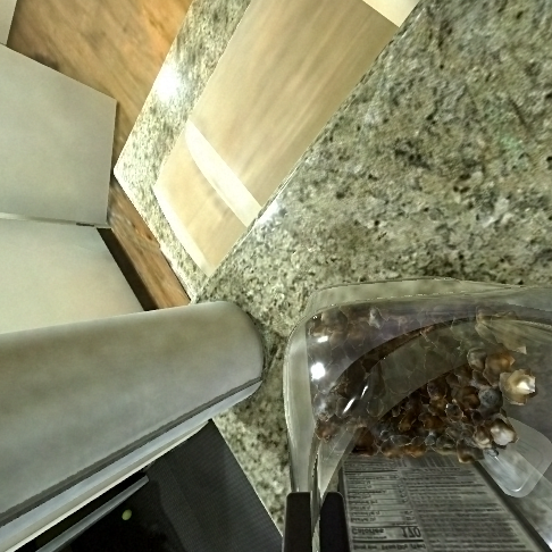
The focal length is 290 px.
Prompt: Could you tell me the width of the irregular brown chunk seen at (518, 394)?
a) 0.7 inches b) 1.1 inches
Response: a

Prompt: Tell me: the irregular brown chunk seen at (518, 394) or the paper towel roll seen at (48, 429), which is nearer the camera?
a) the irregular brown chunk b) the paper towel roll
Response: a

